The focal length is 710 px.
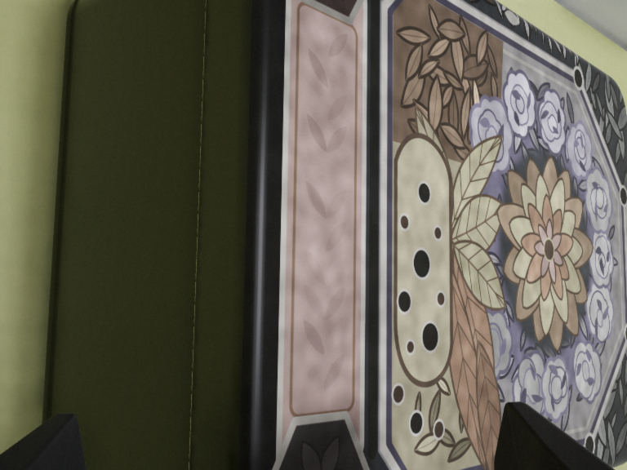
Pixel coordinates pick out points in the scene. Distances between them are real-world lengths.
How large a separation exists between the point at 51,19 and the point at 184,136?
60 millimetres

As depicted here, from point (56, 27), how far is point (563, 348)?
0.15 m

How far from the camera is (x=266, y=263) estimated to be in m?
0.12

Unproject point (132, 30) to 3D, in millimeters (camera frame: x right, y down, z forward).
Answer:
(-38, -43, 149)

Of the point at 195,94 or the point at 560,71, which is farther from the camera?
the point at 560,71

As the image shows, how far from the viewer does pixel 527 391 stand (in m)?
0.18

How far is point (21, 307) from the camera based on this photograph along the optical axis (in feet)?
0.52

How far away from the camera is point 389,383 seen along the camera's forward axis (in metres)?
0.14

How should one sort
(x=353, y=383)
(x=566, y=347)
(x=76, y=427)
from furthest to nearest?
(x=566, y=347)
(x=353, y=383)
(x=76, y=427)

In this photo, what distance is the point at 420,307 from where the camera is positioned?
148 millimetres

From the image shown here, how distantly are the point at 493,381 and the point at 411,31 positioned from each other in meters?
0.08

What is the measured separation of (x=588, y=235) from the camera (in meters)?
0.21

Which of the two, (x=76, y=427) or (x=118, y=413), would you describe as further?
(x=118, y=413)

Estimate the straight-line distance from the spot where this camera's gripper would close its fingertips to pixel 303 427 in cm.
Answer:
0.7

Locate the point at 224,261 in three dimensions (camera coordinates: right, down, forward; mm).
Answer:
(-15, 4, 118)

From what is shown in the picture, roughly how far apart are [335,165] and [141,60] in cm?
4.7

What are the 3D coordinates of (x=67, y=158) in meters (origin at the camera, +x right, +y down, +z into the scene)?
(-0.056, -0.017, 0.163)

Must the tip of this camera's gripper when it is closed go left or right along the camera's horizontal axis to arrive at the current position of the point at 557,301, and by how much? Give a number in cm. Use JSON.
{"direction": "right", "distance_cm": 7.0}

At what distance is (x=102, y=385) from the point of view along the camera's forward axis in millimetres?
143

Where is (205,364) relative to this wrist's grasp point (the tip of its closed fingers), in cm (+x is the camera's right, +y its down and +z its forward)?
(-1.4, -1.1, 0.6)

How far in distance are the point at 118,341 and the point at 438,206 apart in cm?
7.3

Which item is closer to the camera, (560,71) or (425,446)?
(425,446)

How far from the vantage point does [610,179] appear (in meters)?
0.23

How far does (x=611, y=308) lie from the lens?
22.2 centimetres

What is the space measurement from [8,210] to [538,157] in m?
0.13

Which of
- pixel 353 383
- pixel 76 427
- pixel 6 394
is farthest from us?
pixel 6 394
